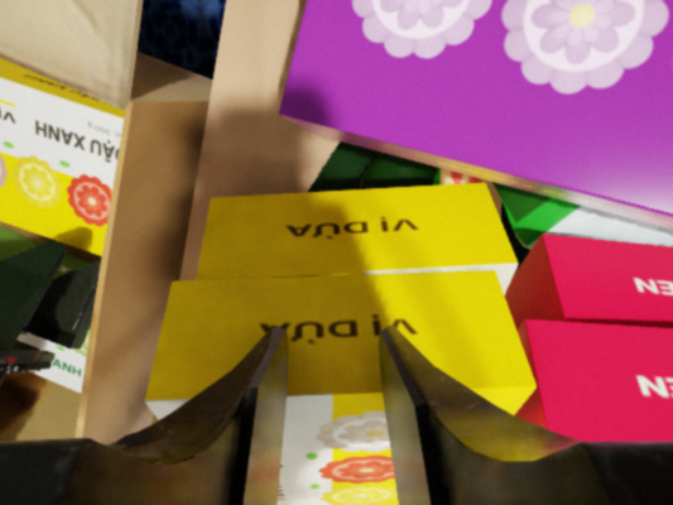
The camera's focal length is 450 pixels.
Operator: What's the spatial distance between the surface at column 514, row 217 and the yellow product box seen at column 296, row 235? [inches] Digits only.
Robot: 4.8
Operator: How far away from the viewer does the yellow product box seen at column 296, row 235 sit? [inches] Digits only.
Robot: 7.9
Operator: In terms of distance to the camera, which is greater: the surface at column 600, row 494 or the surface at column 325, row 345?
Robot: surface at column 325, row 345
